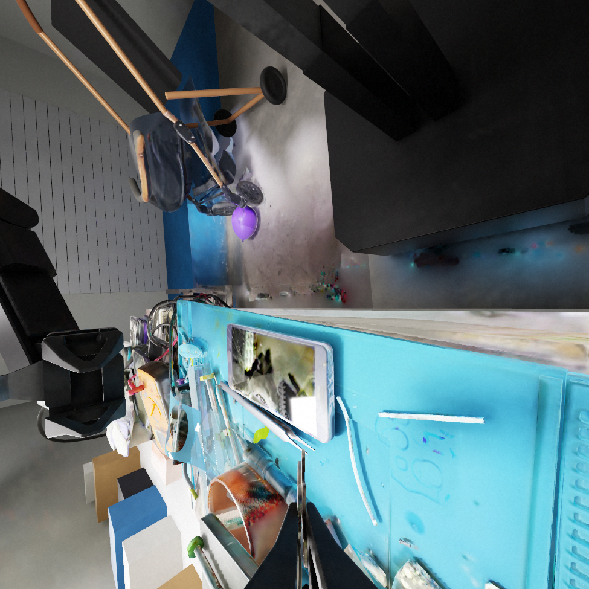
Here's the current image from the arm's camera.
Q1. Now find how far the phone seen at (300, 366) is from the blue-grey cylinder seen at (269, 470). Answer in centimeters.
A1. Approx. 11.2 cm.

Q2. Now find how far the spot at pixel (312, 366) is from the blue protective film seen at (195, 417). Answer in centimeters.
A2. Approx. 21.5 cm.

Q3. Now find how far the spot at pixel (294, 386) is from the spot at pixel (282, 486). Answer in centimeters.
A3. Approx. 9.2 cm.

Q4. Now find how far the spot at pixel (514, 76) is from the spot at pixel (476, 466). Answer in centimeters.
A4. Approx. 73.6 cm.

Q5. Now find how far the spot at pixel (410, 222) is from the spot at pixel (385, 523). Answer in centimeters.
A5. Approx. 66.4 cm.

